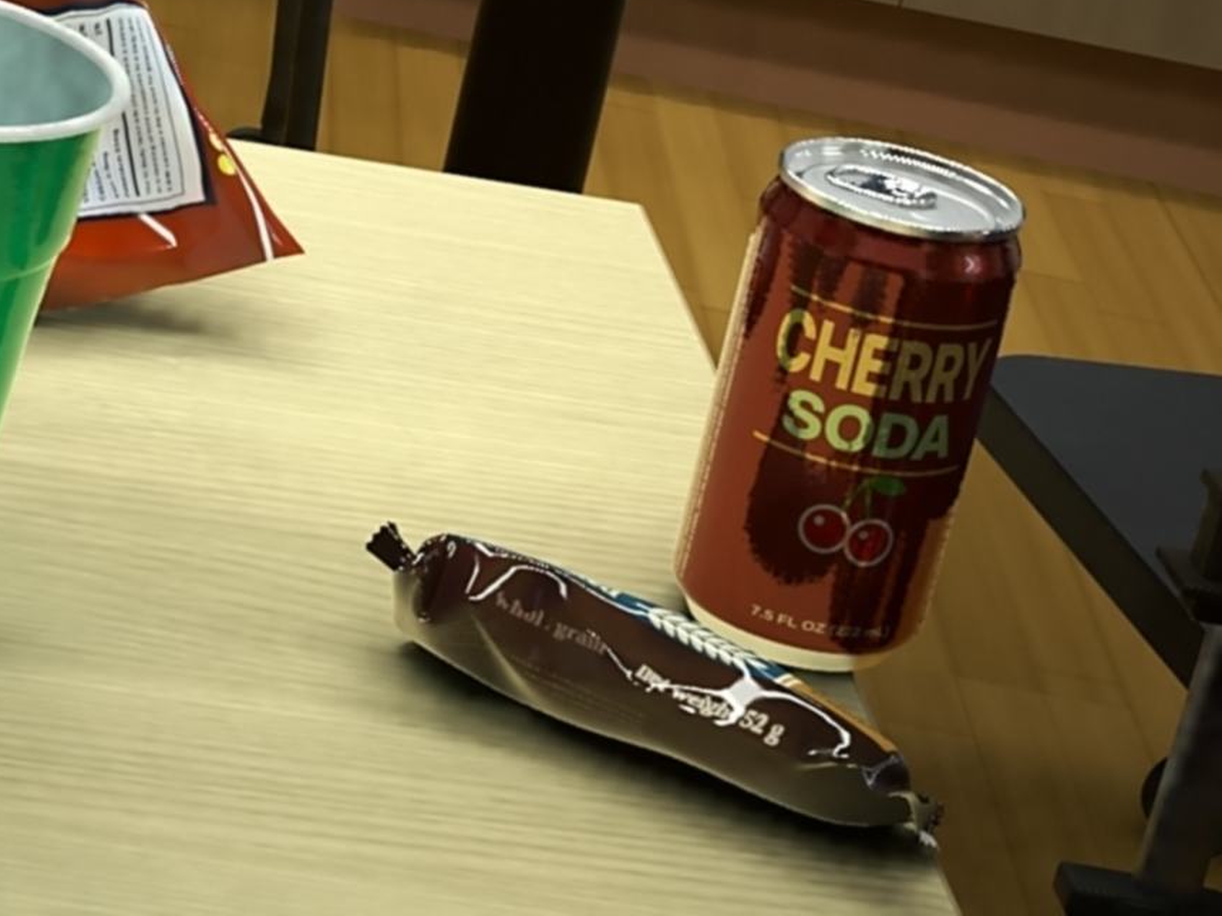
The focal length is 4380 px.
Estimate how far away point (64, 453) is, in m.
0.98
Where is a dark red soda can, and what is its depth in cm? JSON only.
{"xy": [831, 333], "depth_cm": 92.2}
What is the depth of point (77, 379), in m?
1.02
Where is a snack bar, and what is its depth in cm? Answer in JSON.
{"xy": [588, 676], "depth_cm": 88.1}
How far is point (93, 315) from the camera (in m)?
1.07
